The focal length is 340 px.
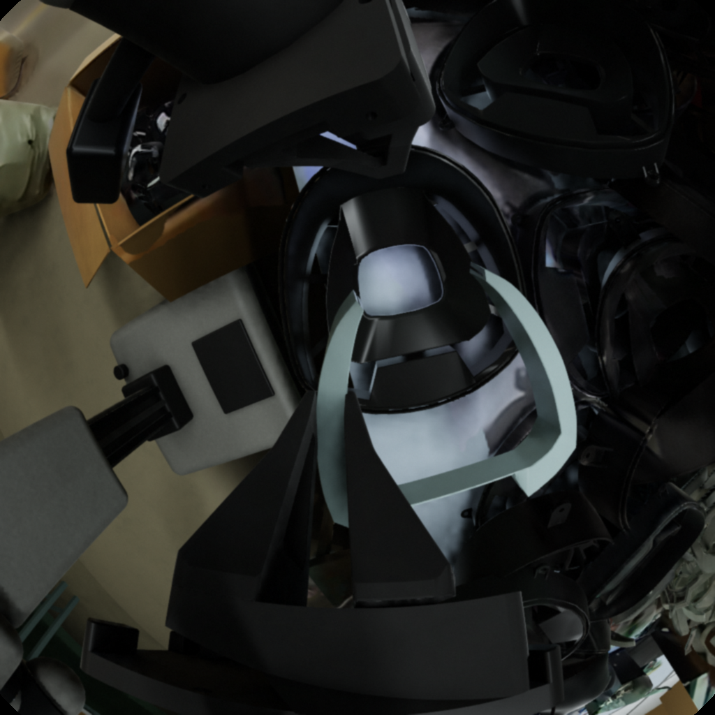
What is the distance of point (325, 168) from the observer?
14.1cm

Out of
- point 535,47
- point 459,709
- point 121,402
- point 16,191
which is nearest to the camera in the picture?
point 459,709

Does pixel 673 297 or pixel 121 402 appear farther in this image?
pixel 121 402

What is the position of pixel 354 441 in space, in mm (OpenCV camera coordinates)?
(-1, 23, 92)

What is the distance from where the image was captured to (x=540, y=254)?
0.167 metres

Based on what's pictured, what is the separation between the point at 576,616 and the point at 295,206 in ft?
0.948

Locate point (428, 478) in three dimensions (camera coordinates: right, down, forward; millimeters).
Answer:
(32, 54, 143)

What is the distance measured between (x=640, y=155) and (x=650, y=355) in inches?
5.22

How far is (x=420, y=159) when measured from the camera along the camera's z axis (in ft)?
0.460

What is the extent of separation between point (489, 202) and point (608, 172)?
0.212ft

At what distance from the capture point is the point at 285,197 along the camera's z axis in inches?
21.48

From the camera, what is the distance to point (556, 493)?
0.606 ft

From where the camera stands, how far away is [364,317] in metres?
0.184

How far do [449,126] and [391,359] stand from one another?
14.4cm

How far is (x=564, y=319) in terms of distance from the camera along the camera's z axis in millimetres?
176

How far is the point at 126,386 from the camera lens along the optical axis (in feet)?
2.334

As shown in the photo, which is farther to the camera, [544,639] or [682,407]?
[544,639]

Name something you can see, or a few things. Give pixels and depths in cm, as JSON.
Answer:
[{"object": "pale curved insert", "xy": [551, 440], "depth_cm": 12.4}]
